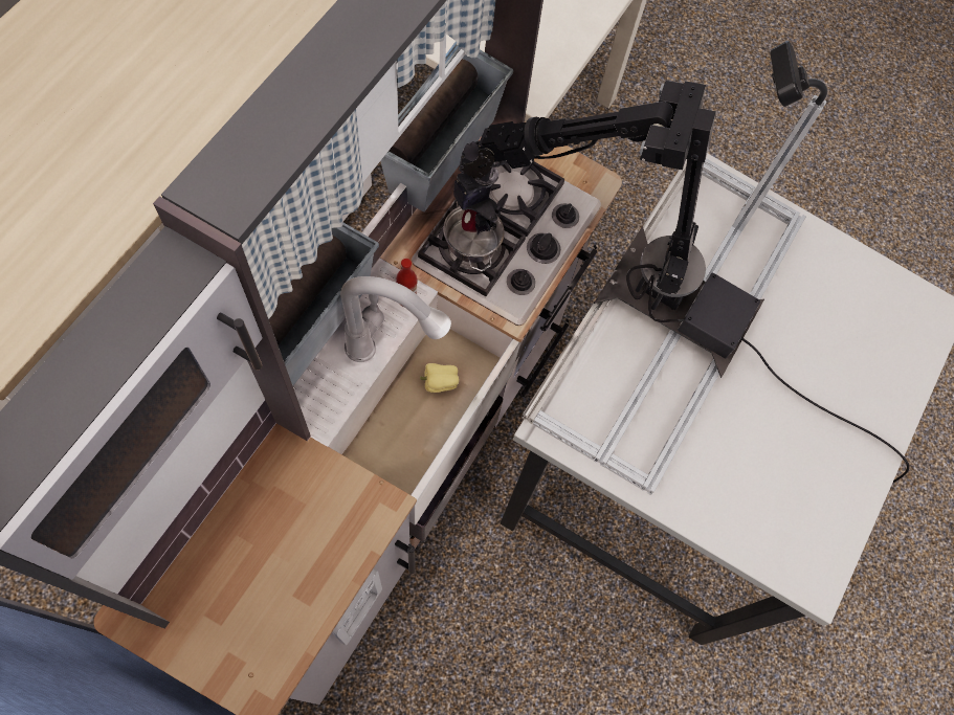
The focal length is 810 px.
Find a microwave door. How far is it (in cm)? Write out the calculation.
Position in the image: (82, 478)
Edge pixels: (35, 564), (250, 307)
Span in pixels = sqrt((250 - 35)**2 + (564 - 307)**2) = 335 px
Actual span ~ 31.9 cm
Distance from the camera = focal length * actual span / span in pixels = 810 * 31.9 / 335 = 77.1 cm
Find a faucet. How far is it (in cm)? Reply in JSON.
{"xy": [425, 314], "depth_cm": 111.7}
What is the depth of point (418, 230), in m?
1.370
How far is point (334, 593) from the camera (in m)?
1.176
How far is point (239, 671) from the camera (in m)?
1.126
